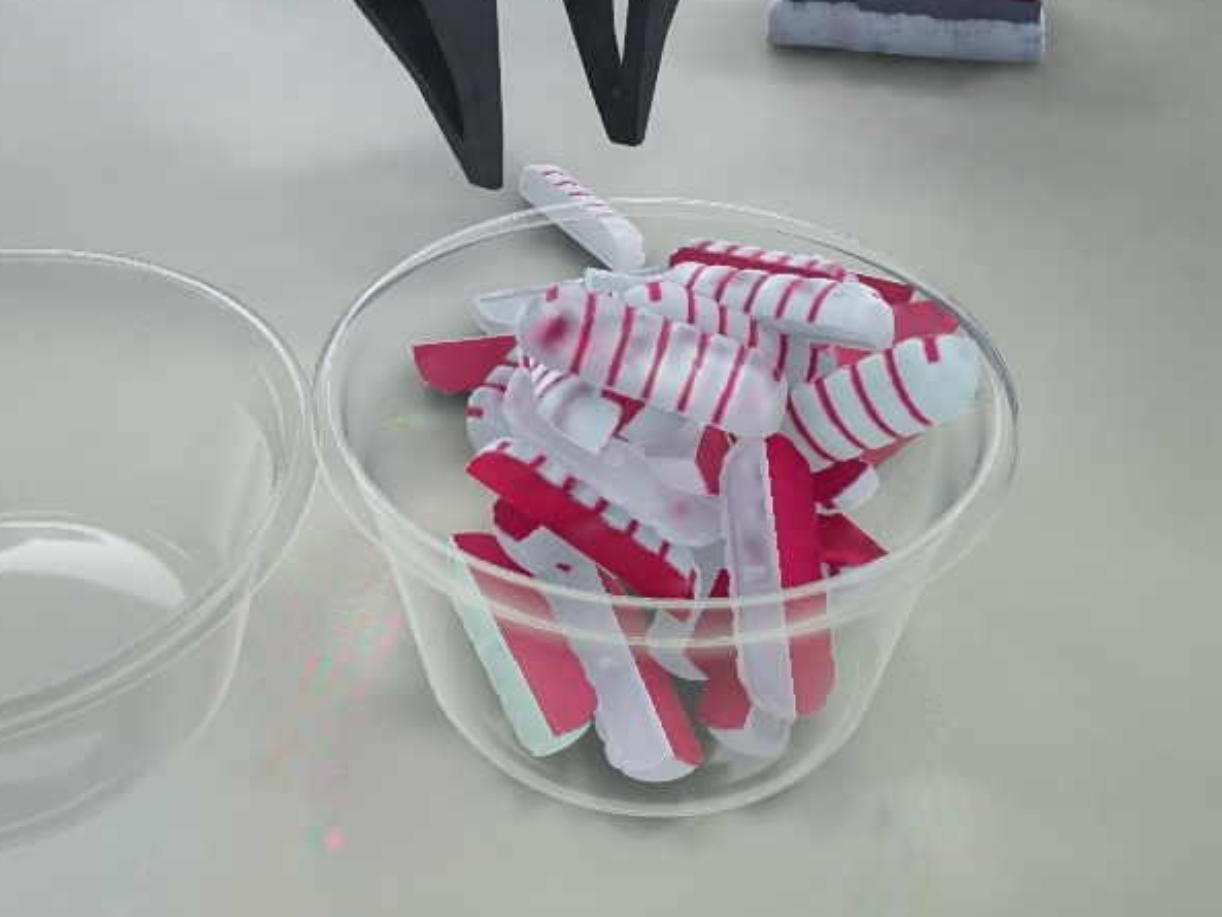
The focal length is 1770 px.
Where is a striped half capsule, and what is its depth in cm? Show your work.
Pixel: (627, 536)
Edge pixels: (483, 449), (698, 593)
Size in the image = sqrt((698 - 483)^2 + (593 - 449)^2) = 259 px
Actual size: about 5.1 cm
Depth = focal length * actual size / size in the image = 1770 * 5.1 / 259 = 34.9 cm
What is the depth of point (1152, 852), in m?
0.322
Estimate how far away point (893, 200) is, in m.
0.508
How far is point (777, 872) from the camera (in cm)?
32.1
